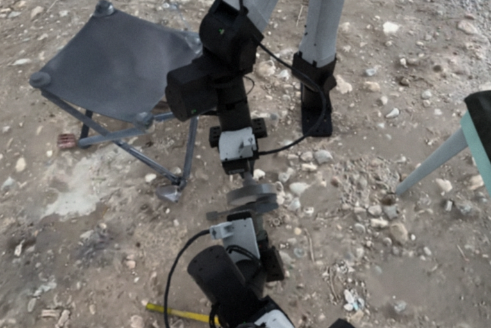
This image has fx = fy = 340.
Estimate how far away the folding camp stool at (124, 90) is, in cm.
73.3
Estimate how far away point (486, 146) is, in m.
0.40
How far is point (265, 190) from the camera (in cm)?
60.4
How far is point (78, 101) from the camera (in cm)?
62.5
